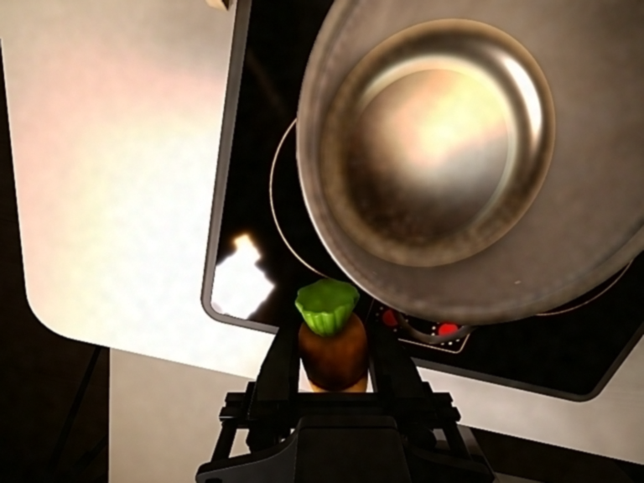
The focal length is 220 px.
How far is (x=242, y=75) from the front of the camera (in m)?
0.11

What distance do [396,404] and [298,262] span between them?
8.1 cm

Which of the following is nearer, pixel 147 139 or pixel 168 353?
pixel 147 139

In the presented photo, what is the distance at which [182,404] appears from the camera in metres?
0.33

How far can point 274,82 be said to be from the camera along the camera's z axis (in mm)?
109

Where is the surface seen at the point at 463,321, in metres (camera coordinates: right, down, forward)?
(0.051, 0.029, 0.081)

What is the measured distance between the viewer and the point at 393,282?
0.09m

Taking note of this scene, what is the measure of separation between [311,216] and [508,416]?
0.22m

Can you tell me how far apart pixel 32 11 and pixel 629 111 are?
0.26 meters

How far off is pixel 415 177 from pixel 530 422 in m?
0.20

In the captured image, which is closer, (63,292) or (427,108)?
(427,108)

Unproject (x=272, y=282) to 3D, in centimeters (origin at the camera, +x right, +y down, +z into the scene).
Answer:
(-3.0, 2.5, 13.6)

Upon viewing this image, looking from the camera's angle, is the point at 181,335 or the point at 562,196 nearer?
the point at 562,196

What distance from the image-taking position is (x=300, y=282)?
136 millimetres

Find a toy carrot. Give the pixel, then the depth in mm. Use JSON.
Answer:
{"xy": [329, 310], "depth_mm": 100}

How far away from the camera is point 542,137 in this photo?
0.11 m

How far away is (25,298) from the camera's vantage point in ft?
2.56

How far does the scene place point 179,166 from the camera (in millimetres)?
123
